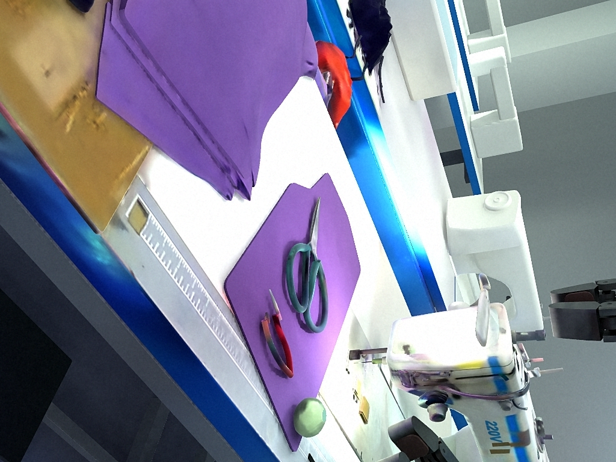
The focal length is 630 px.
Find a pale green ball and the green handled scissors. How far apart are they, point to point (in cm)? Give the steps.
Pale green ball: at (308, 421), depth ≈ 63.9 cm
Green handled scissors: at (304, 309), depth ≈ 69.9 cm
Difference across the image ≈ 10.7 cm
Depth difference = 69.9 - 63.9 = 6.0 cm
Total distance = √(difference across the image² + depth difference²) = √(10.7² + 6.0²) = 12.3 cm
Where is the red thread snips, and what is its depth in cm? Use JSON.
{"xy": [278, 328], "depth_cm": 64.1}
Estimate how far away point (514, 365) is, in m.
0.742
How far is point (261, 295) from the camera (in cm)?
62.9
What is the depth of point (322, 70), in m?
1.097
